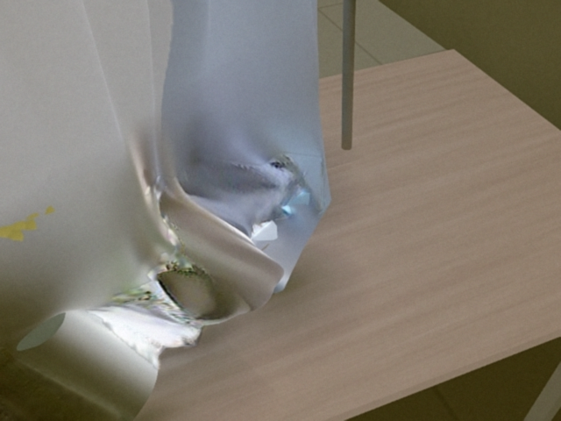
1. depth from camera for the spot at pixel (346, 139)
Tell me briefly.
Roughly 1.085 m.
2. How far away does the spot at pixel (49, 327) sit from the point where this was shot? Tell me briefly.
Depth: 0.724 m.
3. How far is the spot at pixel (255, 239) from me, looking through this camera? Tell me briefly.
Somewhere near 0.858 m.
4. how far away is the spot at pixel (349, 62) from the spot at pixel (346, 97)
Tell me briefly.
0.071 m or so.
